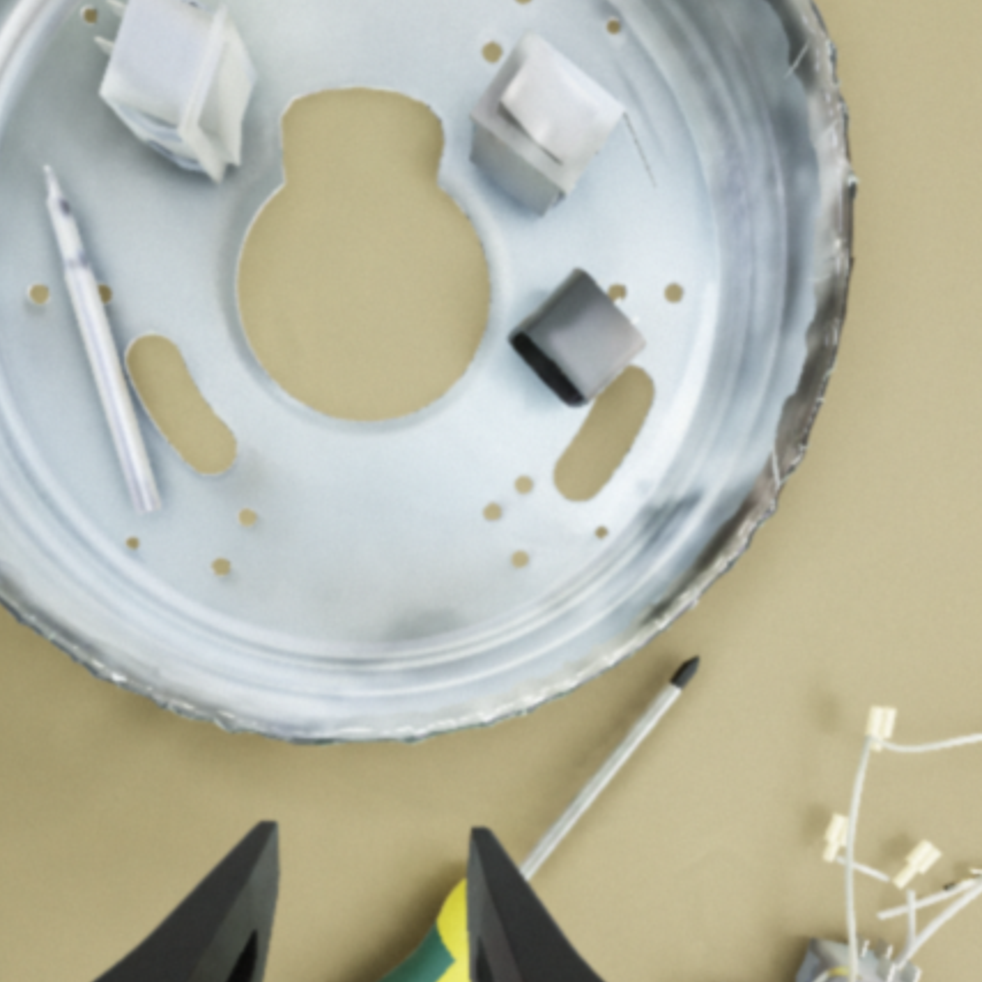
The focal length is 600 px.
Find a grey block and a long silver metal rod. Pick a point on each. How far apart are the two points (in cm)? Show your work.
Grey block: at (532, 129), depth ≈ 14.3 cm
Long silver metal rod: at (100, 339), depth ≈ 16.1 cm
Gap in the image plane ≈ 12.2 cm
Depth gap = 16.1 - 14.3 = 1.8 cm
Straight-line distance = sqrt(gap in the image plane^2 + depth gap^2) = sqrt(12.2^2 + 1.8^2) = 12.3 cm
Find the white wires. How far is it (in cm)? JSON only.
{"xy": [877, 723], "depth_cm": 18.2}
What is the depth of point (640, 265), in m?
0.174
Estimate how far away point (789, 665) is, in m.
0.194
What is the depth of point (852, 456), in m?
0.186
